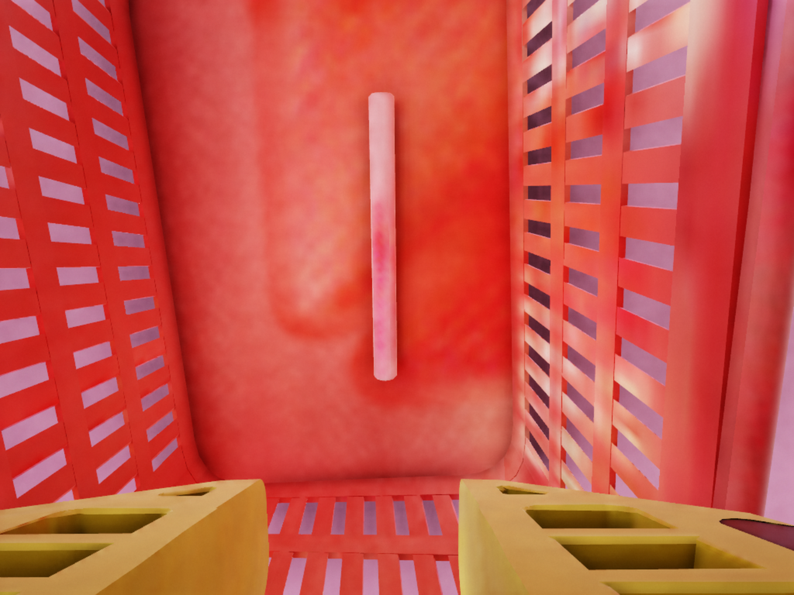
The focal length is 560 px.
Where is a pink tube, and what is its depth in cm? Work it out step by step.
Position in the image: (387, 218)
Edge pixels: (381, 92), (386, 380)
Size in pixels = √((386 − 381)² + (380 − 92)²) = 288 px
Real size ≈ 8.1 cm
Depth = focal length × real size ÷ size in pixels = 560 × 8.1 ÷ 288 = 15.8 cm
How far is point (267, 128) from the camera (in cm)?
16.1
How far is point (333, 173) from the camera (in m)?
0.163
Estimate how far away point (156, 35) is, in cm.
15.6
